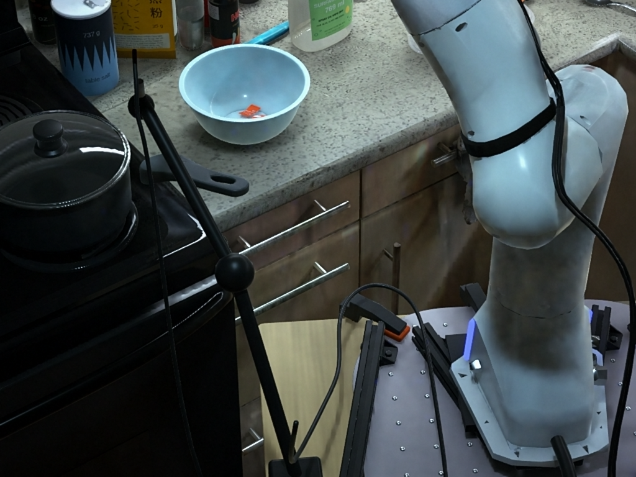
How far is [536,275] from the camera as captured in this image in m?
1.57

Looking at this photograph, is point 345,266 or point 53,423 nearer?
point 53,423

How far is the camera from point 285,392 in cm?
176.5

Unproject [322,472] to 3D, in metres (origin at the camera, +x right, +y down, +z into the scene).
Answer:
(0.005, 0.273, 1.671)

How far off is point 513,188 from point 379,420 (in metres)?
0.42

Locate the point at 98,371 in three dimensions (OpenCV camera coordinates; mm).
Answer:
(-268, 163, 1750)

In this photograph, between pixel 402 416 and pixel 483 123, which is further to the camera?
pixel 402 416

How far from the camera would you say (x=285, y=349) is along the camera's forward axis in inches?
71.62

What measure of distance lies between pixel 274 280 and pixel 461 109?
72.7cm

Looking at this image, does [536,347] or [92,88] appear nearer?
[536,347]

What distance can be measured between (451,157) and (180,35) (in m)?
0.46

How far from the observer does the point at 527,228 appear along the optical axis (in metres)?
1.44

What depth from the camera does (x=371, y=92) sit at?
2.14 metres

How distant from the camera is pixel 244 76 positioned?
6.919 ft

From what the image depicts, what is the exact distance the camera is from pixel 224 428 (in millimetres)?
2038

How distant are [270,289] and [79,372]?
0.44m

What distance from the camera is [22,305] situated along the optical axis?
1750 millimetres
